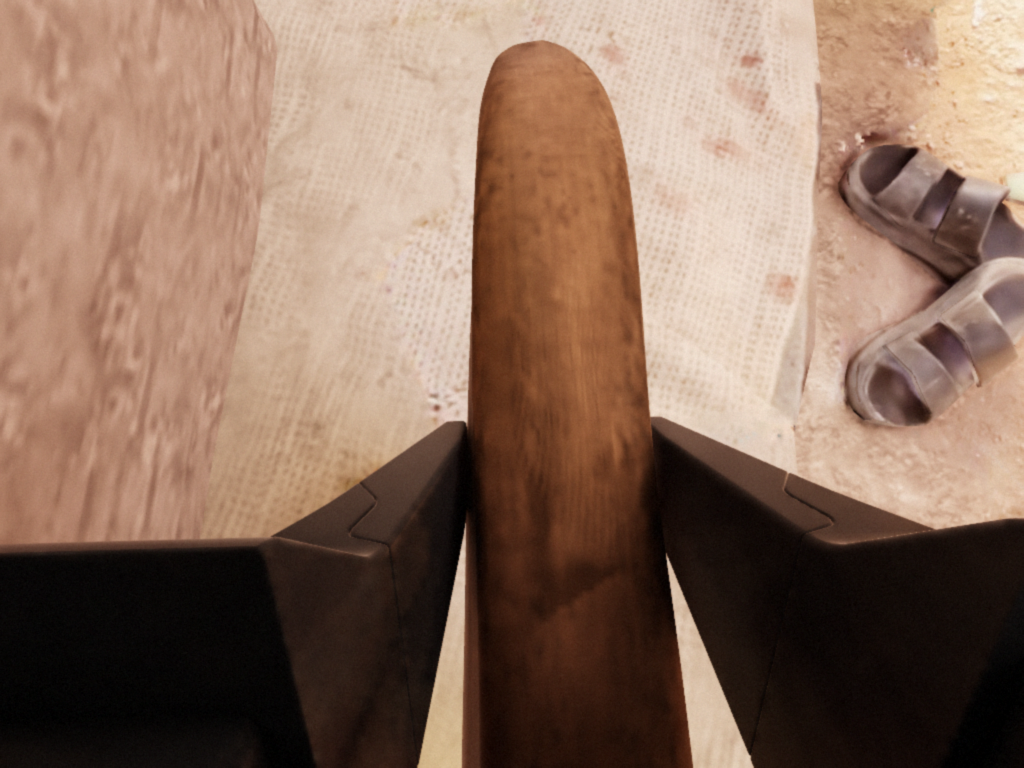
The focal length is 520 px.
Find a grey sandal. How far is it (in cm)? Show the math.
Location: (947, 335)
Edges: (921, 311), (968, 388)
Size in the image = sqrt((968 - 921)^2 + (388 - 311)^2) = 90 px
Actual size ≈ 11.0 cm
Distance from the camera = focal length * actual size / size in the image = 520 * 11.0 / 90 = 63.6 cm
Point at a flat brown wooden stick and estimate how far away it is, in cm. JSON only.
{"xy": [567, 380], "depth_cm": 9.2}
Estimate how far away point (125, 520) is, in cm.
22.4
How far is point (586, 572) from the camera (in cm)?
8.2
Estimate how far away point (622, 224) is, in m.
0.103
